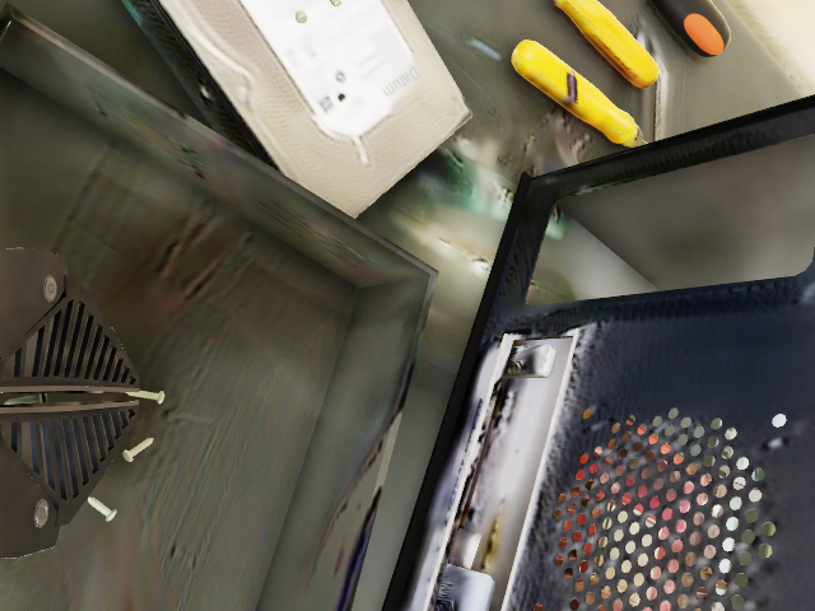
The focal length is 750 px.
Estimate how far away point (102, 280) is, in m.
0.240
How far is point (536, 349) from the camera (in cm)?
32.1
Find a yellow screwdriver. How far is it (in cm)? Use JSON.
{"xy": [609, 122], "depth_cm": 40.6}
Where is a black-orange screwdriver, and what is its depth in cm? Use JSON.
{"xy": [697, 27], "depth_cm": 45.9}
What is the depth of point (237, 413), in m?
0.264
